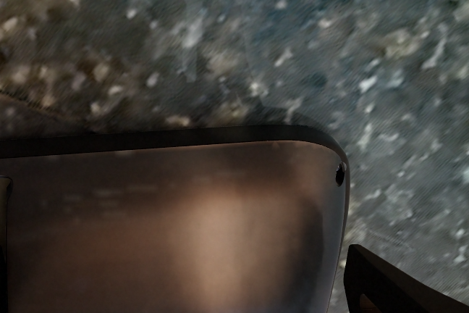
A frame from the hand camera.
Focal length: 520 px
<question>left shift needed to align gripper with the point at 467,218? Return a boolean.</question>
<answer>False</answer>
<question>How much does the wrist need to advance for the fingertips to be even with the point at 467,218 (centimeters)? No need to be exact.</question>
<answer>Approx. 6 centimeters</answer>
<question>Please check if the fingers are aligned to the point at 159,211 within 2.7 centimeters. Return a boolean.</question>
<answer>True</answer>
<question>Find the depth of the point at 159,211. In centimeters, please. No need to be exact.</question>
<answer>Approx. 15 centimeters</answer>
